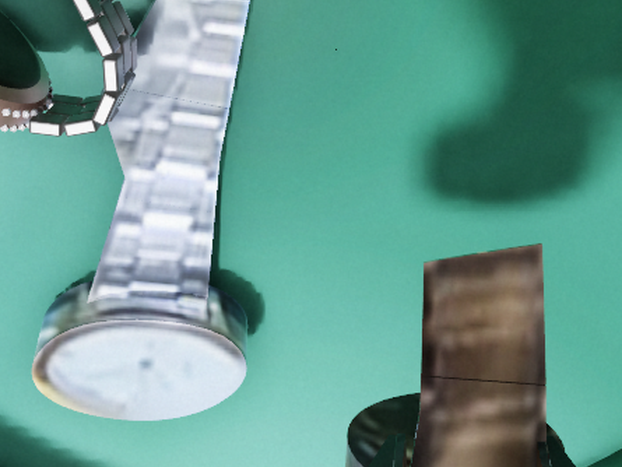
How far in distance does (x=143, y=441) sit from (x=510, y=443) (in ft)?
0.498

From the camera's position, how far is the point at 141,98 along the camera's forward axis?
24.2 centimetres

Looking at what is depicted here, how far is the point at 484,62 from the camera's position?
9.58 inches

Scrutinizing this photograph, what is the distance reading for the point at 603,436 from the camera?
304 millimetres

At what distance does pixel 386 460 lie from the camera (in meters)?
0.162

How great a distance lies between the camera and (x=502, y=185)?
0.260m

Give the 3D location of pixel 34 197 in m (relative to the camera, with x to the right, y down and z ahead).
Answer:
(-0.058, -0.007, 0.260)

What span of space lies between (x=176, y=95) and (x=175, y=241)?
0.111 feet

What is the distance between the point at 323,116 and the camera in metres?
0.250

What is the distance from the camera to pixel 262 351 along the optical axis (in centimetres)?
28.5

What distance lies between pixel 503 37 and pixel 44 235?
107mm

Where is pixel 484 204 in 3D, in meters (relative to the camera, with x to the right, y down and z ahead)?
(0.039, -0.006, 0.263)

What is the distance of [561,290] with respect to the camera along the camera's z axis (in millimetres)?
277

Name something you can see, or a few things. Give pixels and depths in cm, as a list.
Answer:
- silver watch (141,294): 26.4 cm
